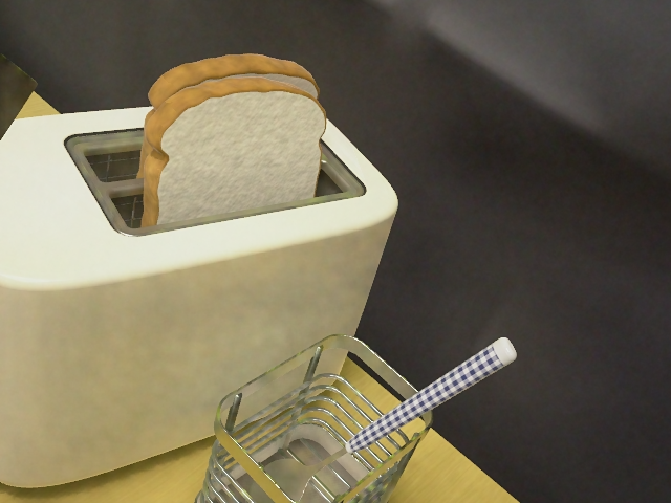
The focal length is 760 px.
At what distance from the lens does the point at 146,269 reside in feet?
1.108

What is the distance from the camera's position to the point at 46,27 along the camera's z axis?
84.9cm

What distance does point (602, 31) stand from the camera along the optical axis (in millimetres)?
494

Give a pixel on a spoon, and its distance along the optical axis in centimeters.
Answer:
[469, 374], 37.9 centimeters

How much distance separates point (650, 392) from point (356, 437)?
0.243 metres

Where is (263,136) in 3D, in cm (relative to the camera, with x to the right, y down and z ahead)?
(-3.7, -5.9, 39.4)

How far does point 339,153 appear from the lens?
44.9 cm

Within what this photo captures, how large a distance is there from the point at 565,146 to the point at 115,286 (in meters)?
0.325

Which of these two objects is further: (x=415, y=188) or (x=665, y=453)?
(x=415, y=188)

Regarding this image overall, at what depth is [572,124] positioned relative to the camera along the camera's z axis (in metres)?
0.510

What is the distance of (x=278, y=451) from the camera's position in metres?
0.463

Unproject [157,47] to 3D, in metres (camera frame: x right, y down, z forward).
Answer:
(-0.172, -0.198, 0.741)

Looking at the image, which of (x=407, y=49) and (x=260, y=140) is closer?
(x=260, y=140)

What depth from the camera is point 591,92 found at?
0.500m

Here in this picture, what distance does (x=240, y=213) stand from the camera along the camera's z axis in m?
0.387

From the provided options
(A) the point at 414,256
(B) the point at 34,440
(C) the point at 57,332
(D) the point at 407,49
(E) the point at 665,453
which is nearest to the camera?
(C) the point at 57,332

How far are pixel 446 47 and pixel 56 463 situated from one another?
0.384 meters

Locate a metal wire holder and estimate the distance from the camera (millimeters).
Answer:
(312, 443), 477 millimeters

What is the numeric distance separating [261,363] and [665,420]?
29.0 centimetres
